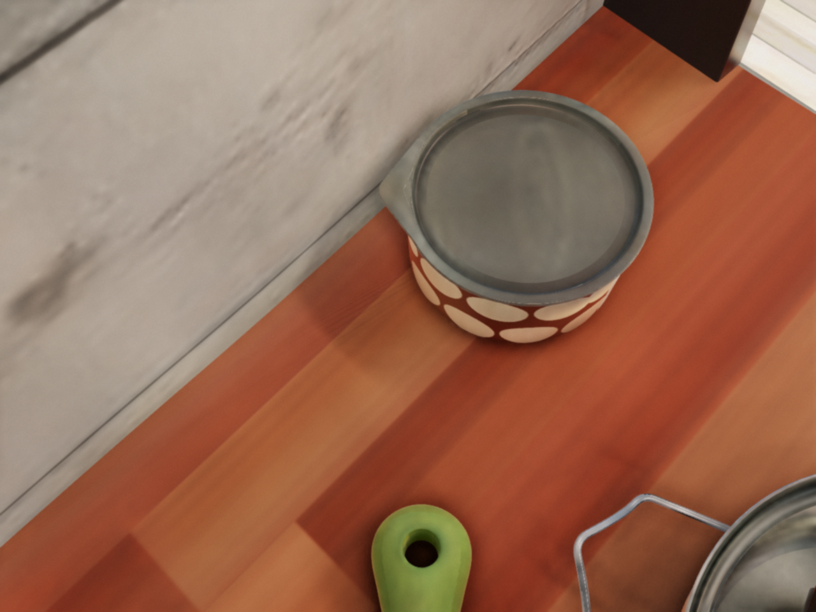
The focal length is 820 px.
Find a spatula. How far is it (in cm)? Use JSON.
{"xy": [444, 578], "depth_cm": 18.4}
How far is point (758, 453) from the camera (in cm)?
21.2
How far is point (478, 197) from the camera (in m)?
0.211
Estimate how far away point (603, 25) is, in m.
0.271
